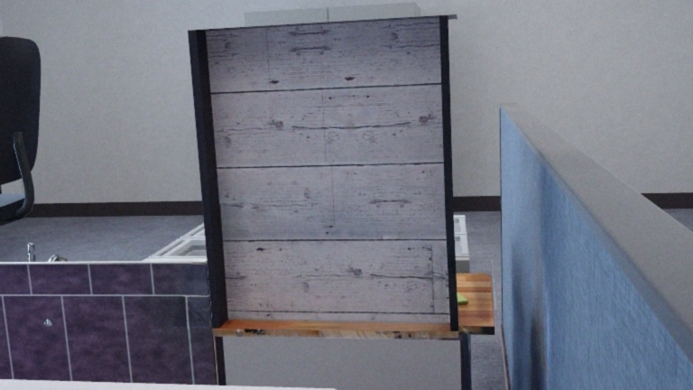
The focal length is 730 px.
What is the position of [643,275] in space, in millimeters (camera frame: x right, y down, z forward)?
(159, 43, 390)

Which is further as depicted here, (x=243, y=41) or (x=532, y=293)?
(x=532, y=293)

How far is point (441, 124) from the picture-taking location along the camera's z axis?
98.5 cm

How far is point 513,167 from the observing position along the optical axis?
5.356 ft

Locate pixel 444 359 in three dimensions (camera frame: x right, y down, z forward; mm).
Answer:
(135, 226, 1005)

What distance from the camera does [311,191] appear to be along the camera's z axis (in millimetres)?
1032

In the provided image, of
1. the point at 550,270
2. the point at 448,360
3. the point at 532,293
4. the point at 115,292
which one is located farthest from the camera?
the point at 532,293

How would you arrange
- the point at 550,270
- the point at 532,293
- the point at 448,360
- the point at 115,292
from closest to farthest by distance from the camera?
the point at 550,270 < the point at 448,360 < the point at 115,292 < the point at 532,293

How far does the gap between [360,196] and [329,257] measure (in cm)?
10.0

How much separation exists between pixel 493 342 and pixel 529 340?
124.8 centimetres

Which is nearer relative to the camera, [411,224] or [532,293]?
[411,224]

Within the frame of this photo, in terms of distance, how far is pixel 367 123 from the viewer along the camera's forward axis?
1002 mm

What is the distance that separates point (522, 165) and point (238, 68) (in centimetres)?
58.4

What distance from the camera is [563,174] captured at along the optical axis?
75.7 centimetres

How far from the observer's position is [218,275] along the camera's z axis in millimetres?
1051

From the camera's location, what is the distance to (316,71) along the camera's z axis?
3.289 ft

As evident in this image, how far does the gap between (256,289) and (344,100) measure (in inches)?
12.00

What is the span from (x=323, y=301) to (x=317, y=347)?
0.215 feet

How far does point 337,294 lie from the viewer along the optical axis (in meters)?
1.051

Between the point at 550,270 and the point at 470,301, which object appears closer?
the point at 550,270

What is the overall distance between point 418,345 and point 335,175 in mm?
261

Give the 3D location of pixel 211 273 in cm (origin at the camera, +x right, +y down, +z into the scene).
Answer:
(-19.2, 11.1, 104.0)

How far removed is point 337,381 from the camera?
3.399 feet
